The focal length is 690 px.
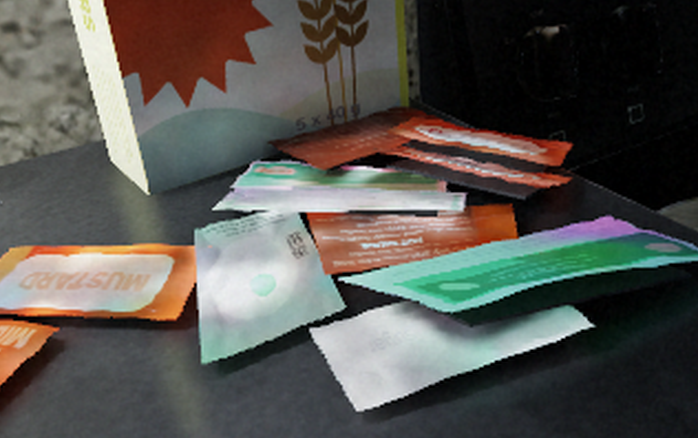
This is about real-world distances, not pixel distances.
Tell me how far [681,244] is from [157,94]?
193 mm

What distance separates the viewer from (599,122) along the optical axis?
465mm

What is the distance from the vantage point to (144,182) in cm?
28.3

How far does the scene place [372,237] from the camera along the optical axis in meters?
0.232

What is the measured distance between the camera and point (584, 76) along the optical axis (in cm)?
45.4

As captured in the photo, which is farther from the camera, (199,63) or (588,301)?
(199,63)

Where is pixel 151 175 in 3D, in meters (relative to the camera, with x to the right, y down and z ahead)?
(-0.080, -0.018, 0.281)

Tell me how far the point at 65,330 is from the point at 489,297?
0.125 m

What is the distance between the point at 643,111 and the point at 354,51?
265 millimetres

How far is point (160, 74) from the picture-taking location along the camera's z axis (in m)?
0.267

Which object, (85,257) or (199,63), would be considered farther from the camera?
(199,63)

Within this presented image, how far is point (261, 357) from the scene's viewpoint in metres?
0.191

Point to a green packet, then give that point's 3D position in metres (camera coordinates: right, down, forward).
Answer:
(480,288), at (0.034, 0.018, 0.181)

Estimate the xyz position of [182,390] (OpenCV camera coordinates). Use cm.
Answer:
(-4.3, 4.4, 18.2)

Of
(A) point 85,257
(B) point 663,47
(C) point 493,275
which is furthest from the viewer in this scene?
(B) point 663,47

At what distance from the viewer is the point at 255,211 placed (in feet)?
0.847

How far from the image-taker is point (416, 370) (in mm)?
174
